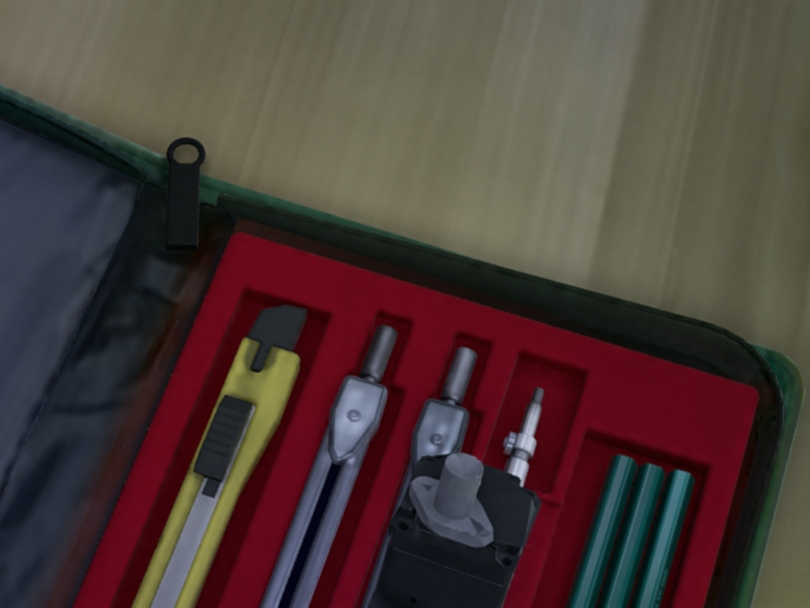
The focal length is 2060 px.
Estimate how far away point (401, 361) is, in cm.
54.8
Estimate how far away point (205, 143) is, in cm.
59.9
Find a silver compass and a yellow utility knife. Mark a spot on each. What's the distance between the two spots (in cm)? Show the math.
Silver compass: at (339, 457), depth ≈ 53.2 cm
Yellow utility knife: at (171, 570), depth ≈ 51.9 cm
Difference across the image ≈ 5.0 cm
Depth difference = 53.2 - 51.9 = 1.3 cm
Distance = √(difference across the image² + depth difference²) = √(5.0² + 1.3²) = 5.2 cm
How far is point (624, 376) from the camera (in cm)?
54.6
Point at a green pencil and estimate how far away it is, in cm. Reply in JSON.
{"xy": [609, 597], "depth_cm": 51.6}
